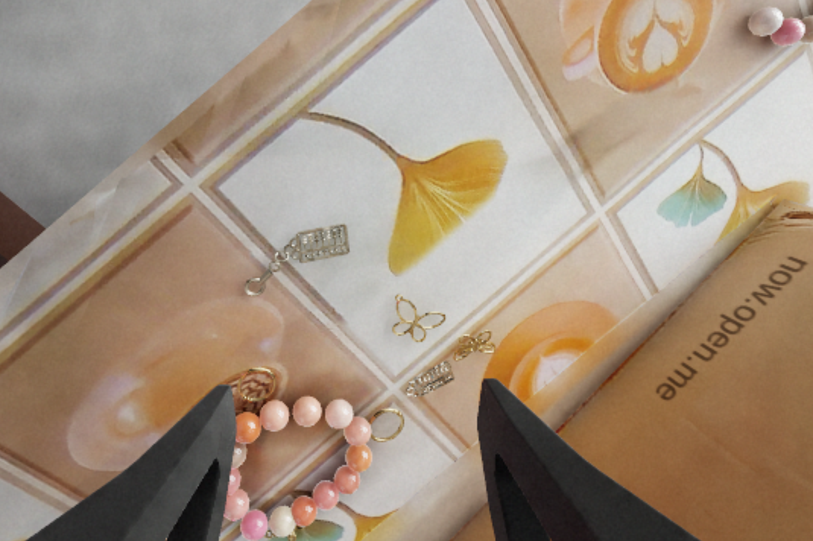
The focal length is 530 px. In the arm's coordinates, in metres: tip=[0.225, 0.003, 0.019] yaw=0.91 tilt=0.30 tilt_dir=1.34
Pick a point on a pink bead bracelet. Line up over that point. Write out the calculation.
Pink bead bracelet: at (354, 453)
Where the gripper would land: (306, 287)
Gap right in the image ≈ 0.014 m
Gap up in the image ≈ -0.064 m
Image right, in the arm's axes = (cos(yaw), sin(yaw)) = (cos(0.91), sin(0.91)) = (0.614, 0.790)
Image up, in the arm's axes = (-sin(yaw), cos(yaw)) = (-0.790, 0.614)
Move = gap right × image right + gap up × image up = 0.014 × (0.614, 0.790) + (-0.064) × (-0.790, 0.614) = (0.059, -0.028) m
Goal = tip + move = (0.225, 0.003) + (0.059, -0.028) = (0.284, -0.025) m
Length of the move = √(0.059² + (-0.028)²) = 0.065 m
Lined up before the move (within 0.02 m)? 0.065 ≥ 0.02, so no
